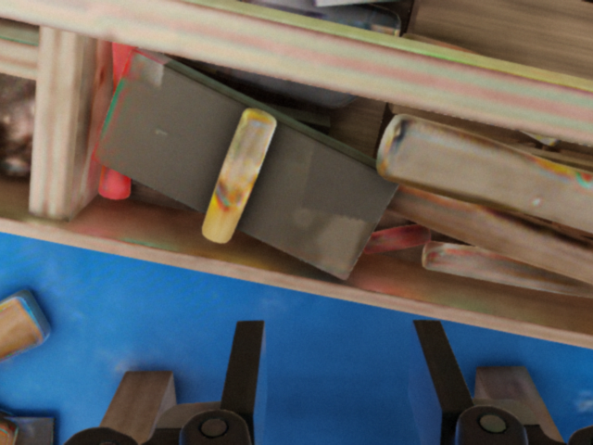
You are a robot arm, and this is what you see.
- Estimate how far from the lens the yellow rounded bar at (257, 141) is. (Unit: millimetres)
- approx. 317 mm
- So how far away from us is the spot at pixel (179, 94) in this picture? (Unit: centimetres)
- approx. 33.1 cm
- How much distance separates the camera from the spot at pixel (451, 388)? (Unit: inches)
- approx. 5.2 in
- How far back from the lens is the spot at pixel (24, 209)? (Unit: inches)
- approx. 14.3 in
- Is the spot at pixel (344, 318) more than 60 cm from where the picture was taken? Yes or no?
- no
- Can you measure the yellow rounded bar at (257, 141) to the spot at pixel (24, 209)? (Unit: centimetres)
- approx. 14.2 cm
